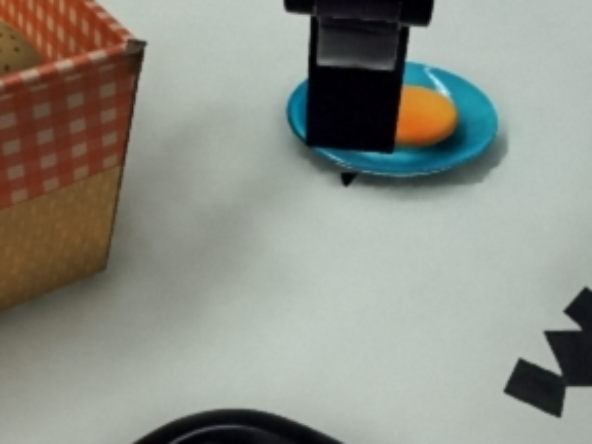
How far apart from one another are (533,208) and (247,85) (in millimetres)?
163

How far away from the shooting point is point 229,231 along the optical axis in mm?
348

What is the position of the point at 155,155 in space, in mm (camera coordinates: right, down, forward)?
(-64, -31, 391)

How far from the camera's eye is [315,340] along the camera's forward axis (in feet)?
0.987

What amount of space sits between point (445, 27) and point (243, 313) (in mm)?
254

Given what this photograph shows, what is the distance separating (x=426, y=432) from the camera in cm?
26.9

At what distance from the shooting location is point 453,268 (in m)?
0.330

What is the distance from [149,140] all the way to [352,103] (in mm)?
225

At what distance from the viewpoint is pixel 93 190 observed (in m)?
0.294

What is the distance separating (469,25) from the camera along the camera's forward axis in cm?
49.3

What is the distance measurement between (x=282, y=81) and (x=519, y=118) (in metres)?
0.122

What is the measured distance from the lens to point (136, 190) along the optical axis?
370 millimetres

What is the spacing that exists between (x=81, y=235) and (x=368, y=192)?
0.414 ft

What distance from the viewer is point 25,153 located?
10.42 inches

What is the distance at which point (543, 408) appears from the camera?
10.88 inches

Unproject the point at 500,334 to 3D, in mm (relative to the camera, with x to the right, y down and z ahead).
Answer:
(73, 40, 302)

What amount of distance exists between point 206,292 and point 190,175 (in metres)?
0.076

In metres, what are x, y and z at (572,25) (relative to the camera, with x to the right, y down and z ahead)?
(0.162, -0.115, 0.493)
